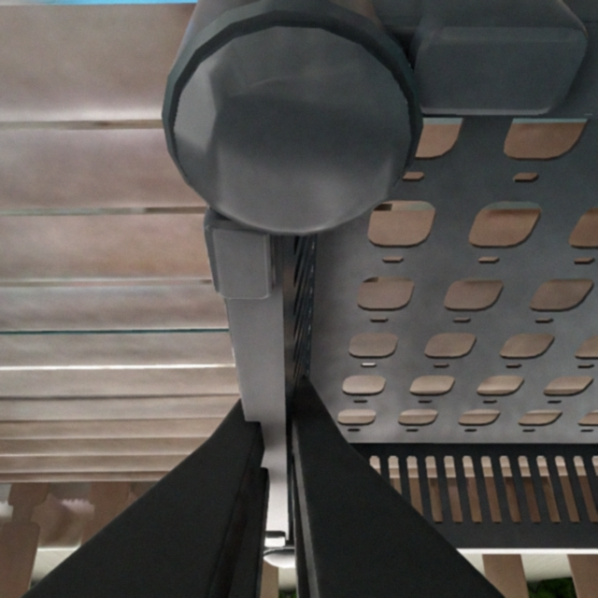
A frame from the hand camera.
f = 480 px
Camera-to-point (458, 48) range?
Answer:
1.3 inches
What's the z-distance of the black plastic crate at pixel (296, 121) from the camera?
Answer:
1.4 inches
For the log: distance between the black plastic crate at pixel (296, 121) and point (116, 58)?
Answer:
4.2 inches
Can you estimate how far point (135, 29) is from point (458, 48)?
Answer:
4.2 inches
